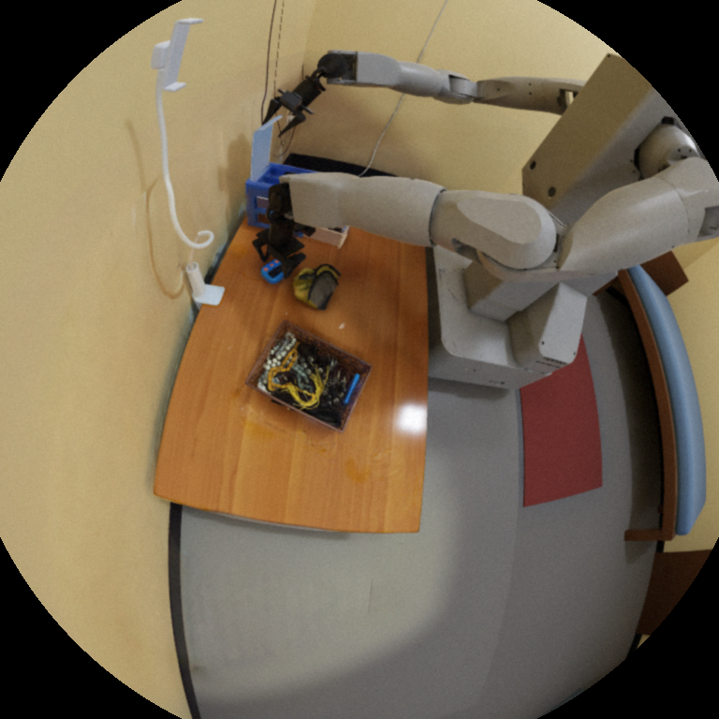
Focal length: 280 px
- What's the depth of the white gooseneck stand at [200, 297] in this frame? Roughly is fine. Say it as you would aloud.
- Sixty centimetres
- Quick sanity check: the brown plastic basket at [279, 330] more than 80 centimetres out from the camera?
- No
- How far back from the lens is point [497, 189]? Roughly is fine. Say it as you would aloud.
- One hundred twenty-six centimetres
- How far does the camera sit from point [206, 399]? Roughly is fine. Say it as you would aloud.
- Fifty-three centimetres
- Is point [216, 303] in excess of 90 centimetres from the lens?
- No
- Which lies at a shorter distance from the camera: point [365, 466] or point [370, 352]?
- Point [365, 466]
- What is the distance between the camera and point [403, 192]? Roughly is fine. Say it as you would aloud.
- Thirty-three centimetres
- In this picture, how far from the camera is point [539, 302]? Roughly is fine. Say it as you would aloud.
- Seventy-two centimetres
